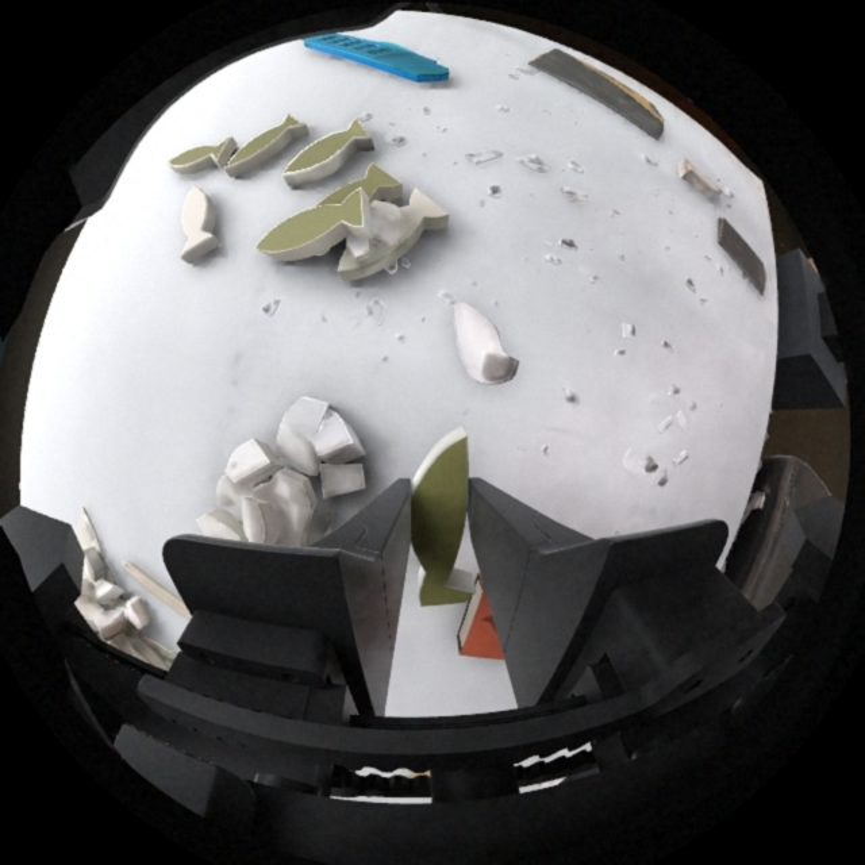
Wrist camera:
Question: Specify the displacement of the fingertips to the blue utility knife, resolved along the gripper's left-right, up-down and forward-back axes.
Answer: left 0.7 inches, up 10.4 inches and forward 4.5 inches

